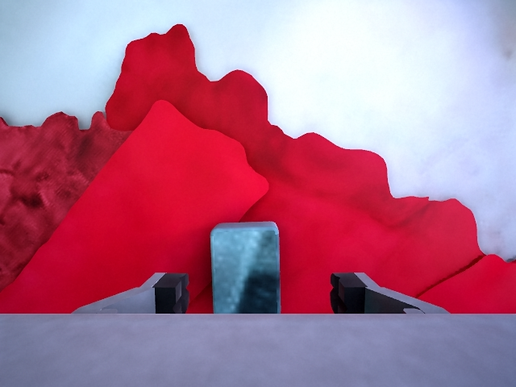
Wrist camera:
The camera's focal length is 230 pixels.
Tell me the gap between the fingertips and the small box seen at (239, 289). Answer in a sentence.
The small box seen at (239, 289) sits 4.8 cm from the gripper's fingertips.
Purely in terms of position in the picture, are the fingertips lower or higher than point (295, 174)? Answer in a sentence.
In the picture, the fingertips appear lower than point (295, 174).
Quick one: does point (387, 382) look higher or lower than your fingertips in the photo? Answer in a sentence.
In the photo, point (387, 382) appears lower than the fingertips.
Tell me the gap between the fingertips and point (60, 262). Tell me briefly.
Point (60, 262) sits 16.5 cm from the gripper's fingertips.
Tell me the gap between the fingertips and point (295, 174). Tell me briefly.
Point (295, 174) sits 9.3 cm from the gripper's fingertips.
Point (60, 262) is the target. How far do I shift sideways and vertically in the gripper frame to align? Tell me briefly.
Move 15.2 cm to the left and 1.2 cm down.
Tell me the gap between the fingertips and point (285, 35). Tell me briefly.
Point (285, 35) sits 17.7 cm from the gripper's fingertips.
